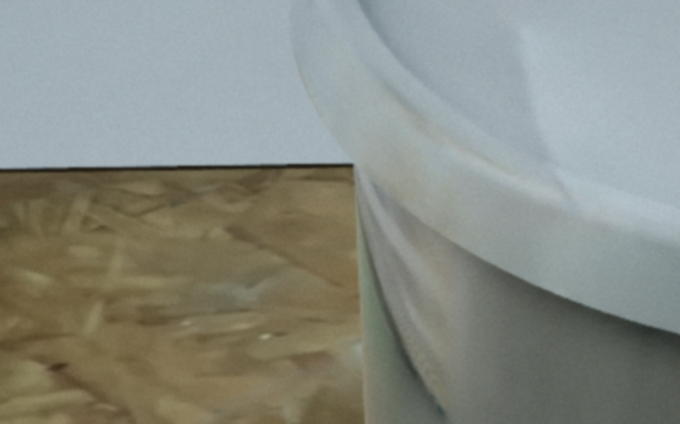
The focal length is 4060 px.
Query: What distance separates the spot at pixel column 168, row 418 from the camera?
1) 58 centimetres 2) 22 centimetres 3) 35 centimetres
Result: 1) 58 centimetres
Query: In this picture, how far from the camera is the spot at pixel column 631, row 322?
1) 92 centimetres 2) 9 centimetres 3) 43 centimetres 4) 20 centimetres
Result: 3) 43 centimetres
Query: In the actual world, the spot at pixel column 335, row 216 is how far from the spot at pixel column 286, row 391?
1) 1 centimetre 2) 2 centimetres 3) 4 centimetres
Result: 3) 4 centimetres
Query: Measure how far the spot at pixel column 168, row 418 and the spot at pixel column 631, row 322 are from each other.
1) 8 centimetres 2) 16 centimetres 3) 31 centimetres 4) 4 centimetres
Result: 2) 16 centimetres
Query: From this vantage point, how far off is the spot at pixel column 624, row 0?
1) 45 centimetres 2) 89 centimetres 3) 351 centimetres 4) 177 centimetres
Result: 1) 45 centimetres
